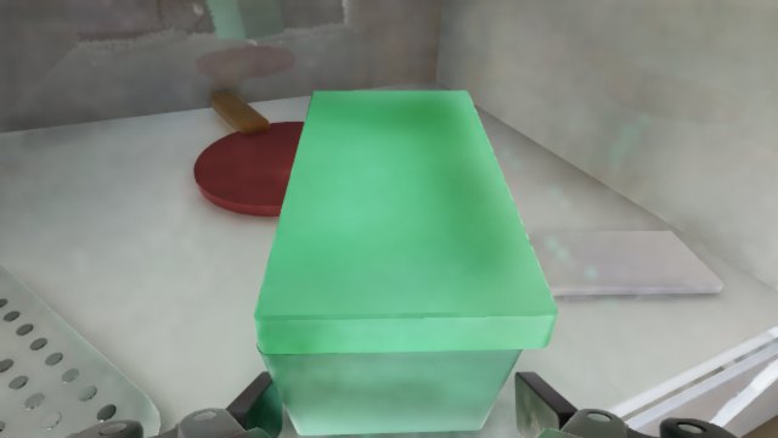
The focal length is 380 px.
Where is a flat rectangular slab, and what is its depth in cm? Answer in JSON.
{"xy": [630, 252], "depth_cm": 23.4}
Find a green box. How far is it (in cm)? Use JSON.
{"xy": [358, 282], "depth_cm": 10.6}
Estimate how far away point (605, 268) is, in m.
0.222
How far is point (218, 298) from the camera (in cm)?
21.3
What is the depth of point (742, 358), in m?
0.247
